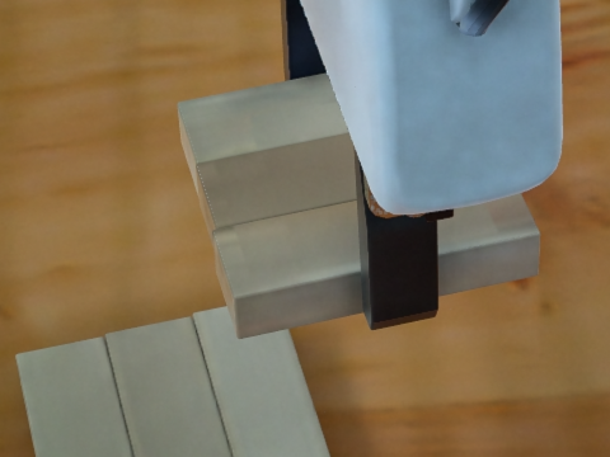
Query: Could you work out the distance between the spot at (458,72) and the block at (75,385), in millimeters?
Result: Roughly 221 mm in a straight line.
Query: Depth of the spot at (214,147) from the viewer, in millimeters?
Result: Looks like 546 mm.
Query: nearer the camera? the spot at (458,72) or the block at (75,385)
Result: Should be the spot at (458,72).
